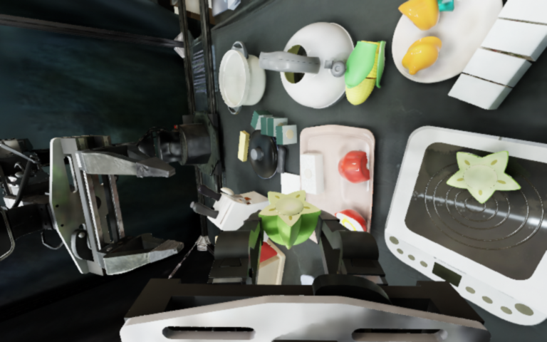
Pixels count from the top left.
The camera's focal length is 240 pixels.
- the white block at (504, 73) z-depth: 8.0 inches
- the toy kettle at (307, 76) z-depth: 13.2 inches
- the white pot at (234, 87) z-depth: 22.7 inches
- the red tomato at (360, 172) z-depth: 13.6 inches
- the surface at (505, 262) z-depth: 8.9 inches
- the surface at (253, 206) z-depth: 21.1 inches
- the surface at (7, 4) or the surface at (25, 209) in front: the surface at (25, 209)
